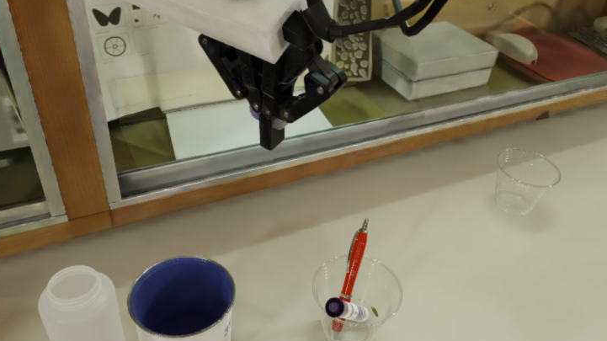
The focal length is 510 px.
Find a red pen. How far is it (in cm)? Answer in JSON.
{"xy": [359, 241], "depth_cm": 55.6}
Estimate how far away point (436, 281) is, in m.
0.655
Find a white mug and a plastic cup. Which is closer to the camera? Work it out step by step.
White mug: at (184, 303), depth: about 55.3 cm
Plastic cup: at (538, 172), depth: about 79.7 cm
Compare the depths: 55.3 < 79.7
Closer: white mug
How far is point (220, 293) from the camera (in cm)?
53.0
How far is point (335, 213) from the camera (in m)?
0.734
